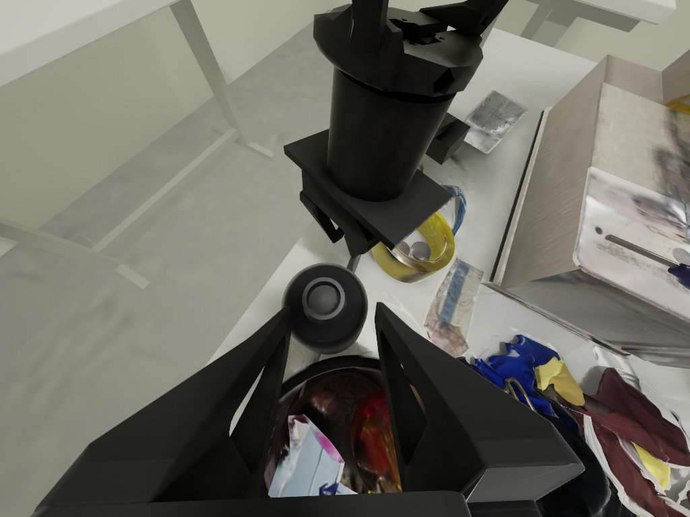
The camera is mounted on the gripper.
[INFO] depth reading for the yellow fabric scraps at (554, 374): 0.22 m.
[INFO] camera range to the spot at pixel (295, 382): 0.12 m.
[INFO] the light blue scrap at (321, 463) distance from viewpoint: 0.15 m.
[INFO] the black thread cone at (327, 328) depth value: 0.13 m.
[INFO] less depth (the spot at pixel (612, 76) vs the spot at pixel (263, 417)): The spot at pixel (263, 417).
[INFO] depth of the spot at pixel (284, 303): 0.14 m.
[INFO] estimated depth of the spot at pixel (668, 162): 0.22 m.
